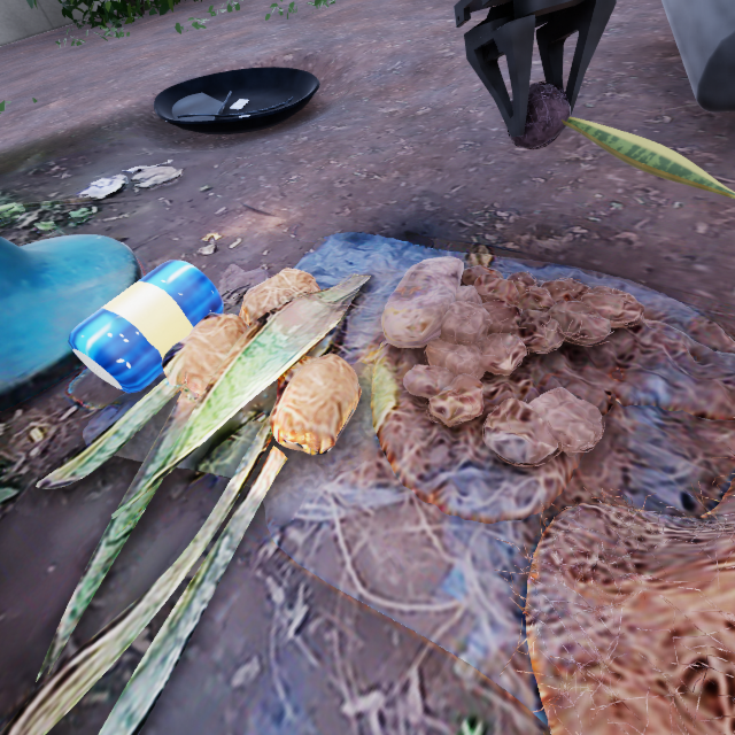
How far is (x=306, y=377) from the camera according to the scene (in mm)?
249

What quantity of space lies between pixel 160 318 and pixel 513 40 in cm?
32.8

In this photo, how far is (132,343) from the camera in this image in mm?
289

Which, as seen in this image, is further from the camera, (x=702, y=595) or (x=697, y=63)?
(x=697, y=63)

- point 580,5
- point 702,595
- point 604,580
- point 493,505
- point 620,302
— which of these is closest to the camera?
point 702,595

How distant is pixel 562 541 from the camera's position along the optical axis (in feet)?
0.64

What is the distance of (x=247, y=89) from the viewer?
957 mm

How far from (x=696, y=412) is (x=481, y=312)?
0.461ft

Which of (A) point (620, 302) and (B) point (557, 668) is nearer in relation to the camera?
(B) point (557, 668)

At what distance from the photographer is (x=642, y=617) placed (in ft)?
0.51

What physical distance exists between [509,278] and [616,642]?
0.23m

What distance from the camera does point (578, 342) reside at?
0.26 metres

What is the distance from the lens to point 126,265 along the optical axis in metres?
0.42

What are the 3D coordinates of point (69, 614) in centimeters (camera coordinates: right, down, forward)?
(-16.8, 13.9, 22.0)

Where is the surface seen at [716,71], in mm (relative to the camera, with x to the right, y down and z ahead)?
(318, -270, 357)

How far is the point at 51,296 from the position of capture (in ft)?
1.25

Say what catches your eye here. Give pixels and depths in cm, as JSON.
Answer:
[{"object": "leaf cutting", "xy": [302, 325], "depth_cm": 29.5}]

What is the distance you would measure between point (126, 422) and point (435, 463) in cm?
22.3
